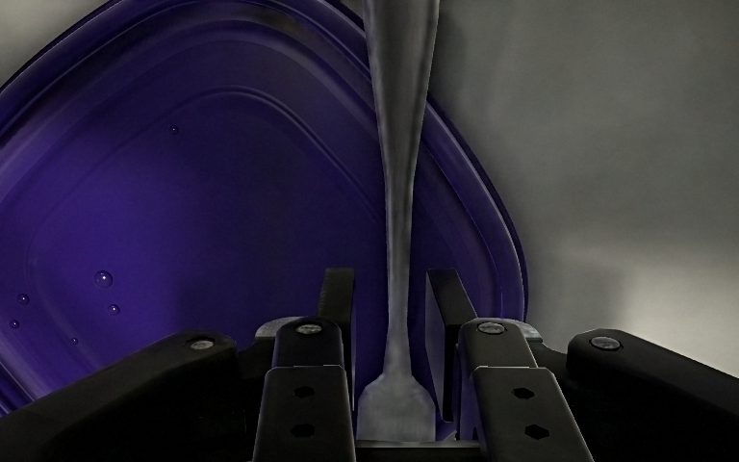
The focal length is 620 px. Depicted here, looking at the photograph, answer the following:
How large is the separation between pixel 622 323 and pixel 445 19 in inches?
4.41

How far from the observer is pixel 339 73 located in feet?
0.595

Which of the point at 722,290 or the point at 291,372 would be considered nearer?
the point at 291,372

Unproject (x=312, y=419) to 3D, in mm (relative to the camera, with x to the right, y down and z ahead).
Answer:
(-7, 23, 76)

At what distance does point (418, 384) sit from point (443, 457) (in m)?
0.117

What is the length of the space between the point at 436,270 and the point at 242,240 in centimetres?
7.0

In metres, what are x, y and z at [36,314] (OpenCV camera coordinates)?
(-0.107, 0.027, 0.199)

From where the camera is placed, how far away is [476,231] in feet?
0.638

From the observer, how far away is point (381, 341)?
0.203m

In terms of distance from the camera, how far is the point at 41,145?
0.185m

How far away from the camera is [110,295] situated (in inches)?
7.80

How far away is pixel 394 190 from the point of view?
177 millimetres

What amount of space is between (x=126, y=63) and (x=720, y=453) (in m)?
0.171

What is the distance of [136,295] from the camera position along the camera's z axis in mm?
198

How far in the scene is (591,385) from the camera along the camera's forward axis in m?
0.104

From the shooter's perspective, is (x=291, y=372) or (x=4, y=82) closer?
(x=291, y=372)

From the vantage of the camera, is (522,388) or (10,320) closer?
(522,388)
